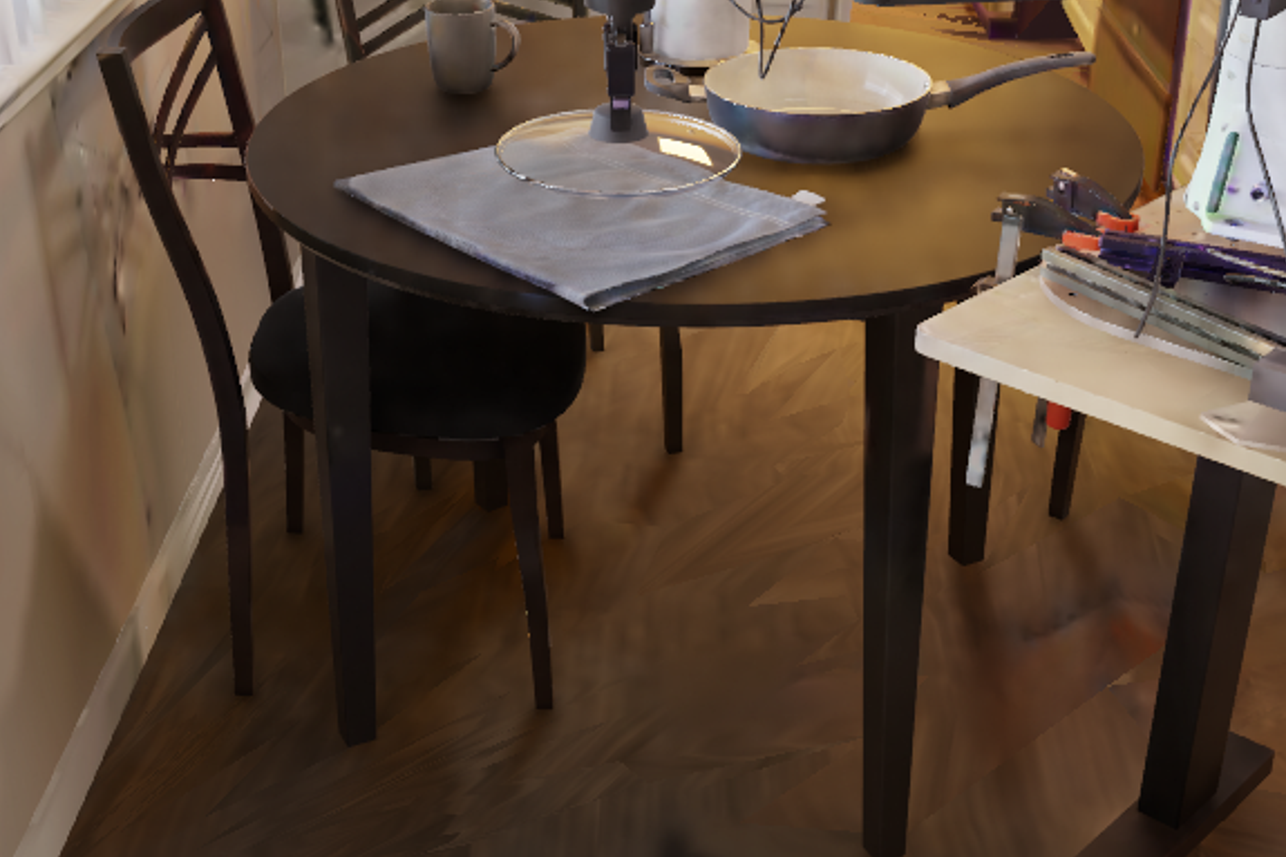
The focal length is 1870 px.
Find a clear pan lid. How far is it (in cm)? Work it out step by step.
Position in the image: (598, 155)
Opposite edges: (494, 151), (742, 151)
Size in pixels = 742 - 494 = 248 px
True size ≈ 26.9 cm
Distance from the camera = focal length * true size / size in pixels = 1870 * 26.9 / 248 = 202.8 cm
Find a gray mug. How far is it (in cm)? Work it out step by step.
Position in the image: (452, 39)
Opposite edges: (427, 44), (518, 44)
Size in pixels = 518 - 427 = 91 px
True size ≈ 11.6 cm
Distance from the camera = focal length * true size / size in pixels = 1870 * 11.6 / 91 = 238.4 cm
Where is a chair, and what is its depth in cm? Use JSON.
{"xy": [345, 3], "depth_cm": 302.9}
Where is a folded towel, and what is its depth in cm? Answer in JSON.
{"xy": [712, 229], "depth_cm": 193.7}
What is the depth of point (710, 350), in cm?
343.2
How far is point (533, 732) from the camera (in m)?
2.414
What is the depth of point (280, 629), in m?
2.632
